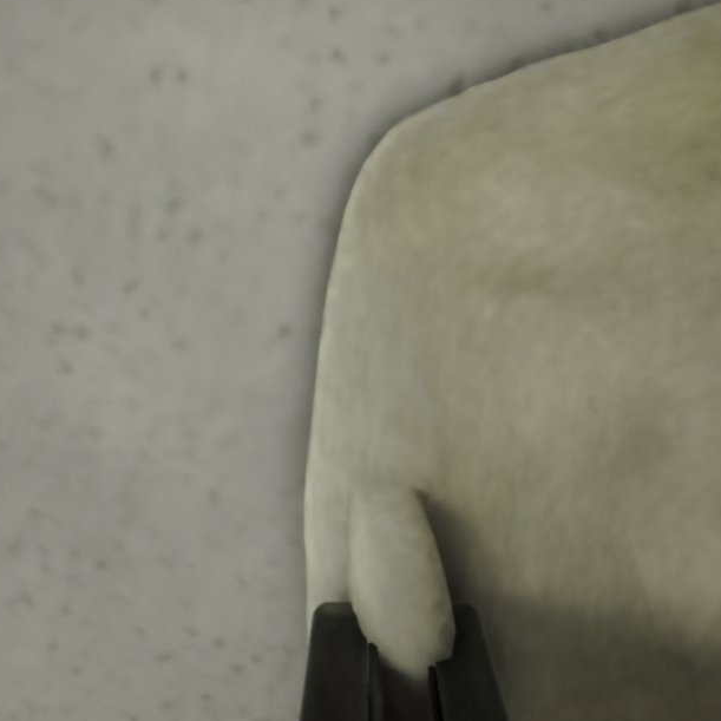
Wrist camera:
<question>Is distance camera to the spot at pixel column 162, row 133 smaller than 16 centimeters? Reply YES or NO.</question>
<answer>YES</answer>
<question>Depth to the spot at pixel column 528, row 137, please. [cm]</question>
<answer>7.4 centimeters</answer>
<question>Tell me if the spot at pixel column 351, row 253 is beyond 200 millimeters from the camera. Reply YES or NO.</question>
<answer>NO</answer>
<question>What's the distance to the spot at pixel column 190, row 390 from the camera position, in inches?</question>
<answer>3.6 inches</answer>
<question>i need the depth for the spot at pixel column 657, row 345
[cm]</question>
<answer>7.3 centimeters</answer>
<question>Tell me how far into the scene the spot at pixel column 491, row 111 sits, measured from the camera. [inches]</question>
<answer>2.9 inches</answer>
